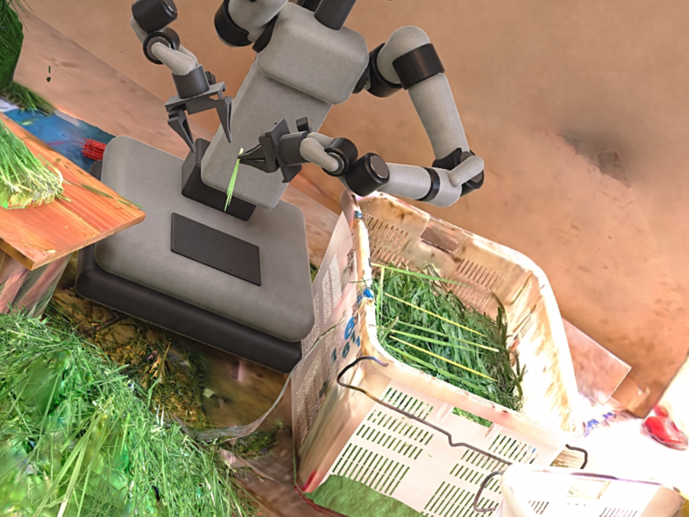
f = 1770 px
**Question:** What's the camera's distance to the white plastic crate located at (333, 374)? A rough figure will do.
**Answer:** 3.4 metres.

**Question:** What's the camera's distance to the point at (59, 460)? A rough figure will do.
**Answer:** 2.7 metres.

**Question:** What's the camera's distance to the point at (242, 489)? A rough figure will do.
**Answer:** 3.3 metres.

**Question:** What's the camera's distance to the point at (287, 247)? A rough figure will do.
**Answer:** 3.7 metres.

